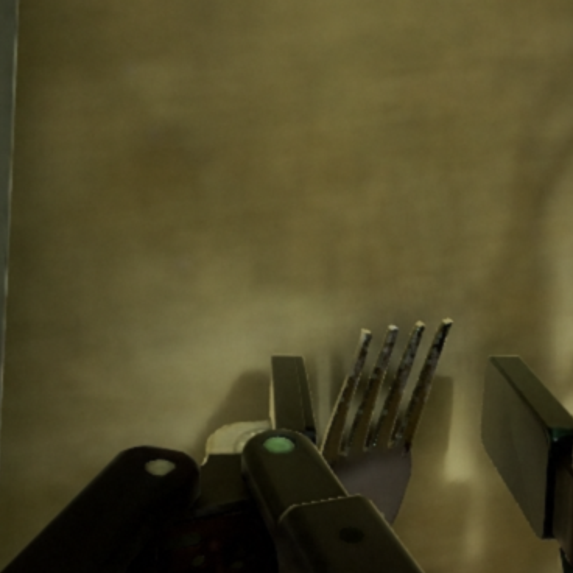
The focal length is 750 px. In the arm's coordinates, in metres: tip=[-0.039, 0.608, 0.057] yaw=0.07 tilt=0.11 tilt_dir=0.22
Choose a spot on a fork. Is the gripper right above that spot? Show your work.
Fork: pixel (365, 467)
Going straight down, the gripper lands at: (373, 361)
Offset right in the picture ~ -0.002 m
Offset up in the picture ~ -0.025 m
Picture right, in the arm's axes = (cos(yaw), sin(yaw)) = (cos(0.07), sin(0.07)) = (0.998, 0.070)
Picture up, in the arm's axes = (-sin(yaw), cos(yaw)) = (-0.070, 0.998)
Move = offset right * picture right + offset up * picture up = -0.002 * (0.998, 0.070) + (-0.025) * (-0.070, 0.998) = (0.000, -0.025) m
Target = tip + move = (-0.039, 0.608) + (0.000, -0.025) = (-0.039, 0.583) m
Length of the move = sqrt(0.000**2 + (-0.025)**2) = 0.025 m
Lined up (within 0.02 m)? 0.025 >= 0.02, so no
